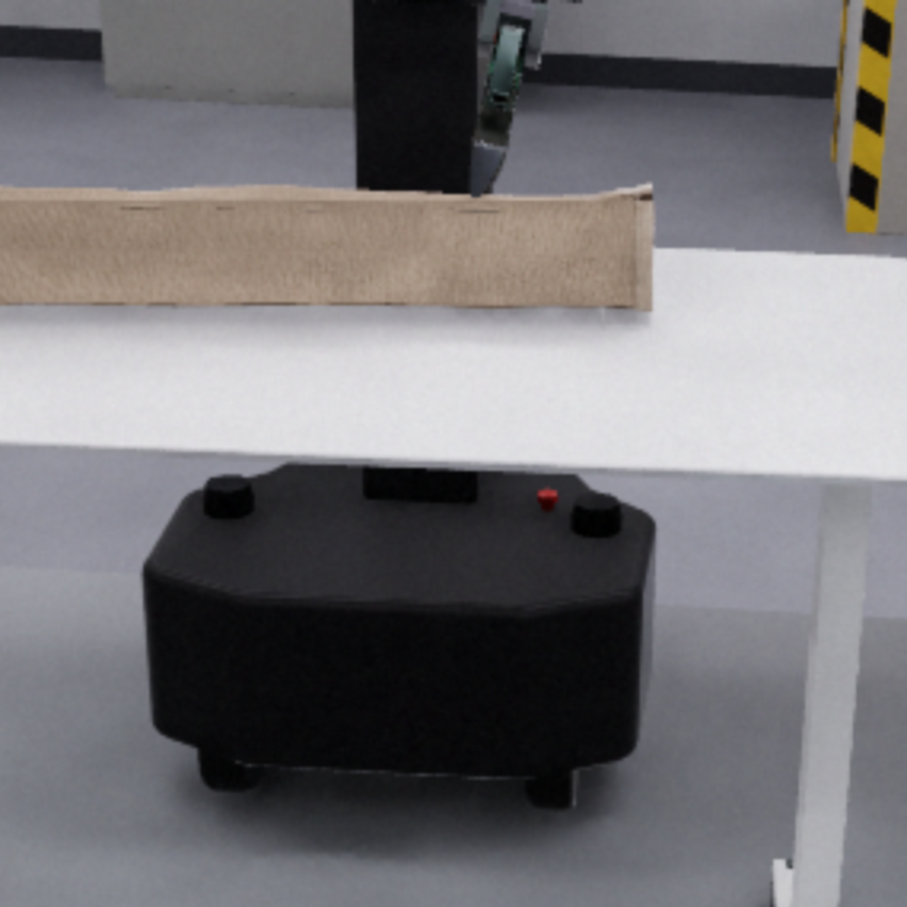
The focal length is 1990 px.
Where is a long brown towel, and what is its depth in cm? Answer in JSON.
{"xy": [128, 259], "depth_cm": 172.9}
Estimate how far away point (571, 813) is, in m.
2.479
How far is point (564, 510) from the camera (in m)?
2.579
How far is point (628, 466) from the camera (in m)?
1.469
